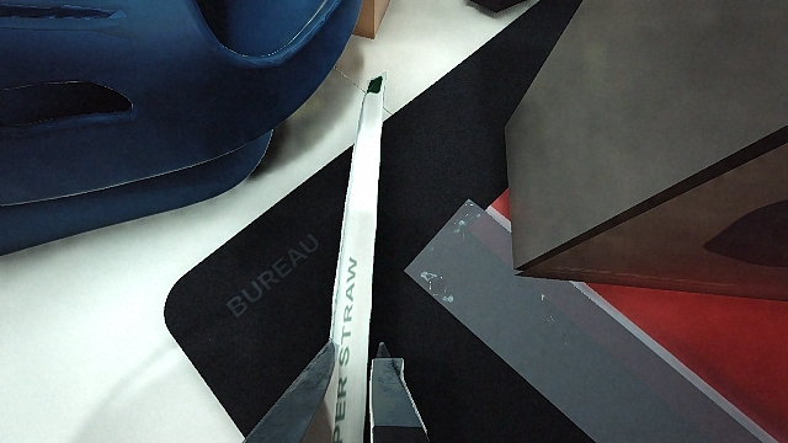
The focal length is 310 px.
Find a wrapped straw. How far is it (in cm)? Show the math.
Location: (358, 220)
Endpoints: (338, 256), (374, 258)
Span in pixels = sqrt((374 - 338)**2 + (258 - 256)**2) = 36 px
Physical span ~ 1.3 cm
Distance = focal length * physical span / span in pixels = 310 * 1.3 / 36 = 11.2 cm
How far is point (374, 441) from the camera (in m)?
0.07
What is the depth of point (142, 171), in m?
0.11
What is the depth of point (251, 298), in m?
0.12
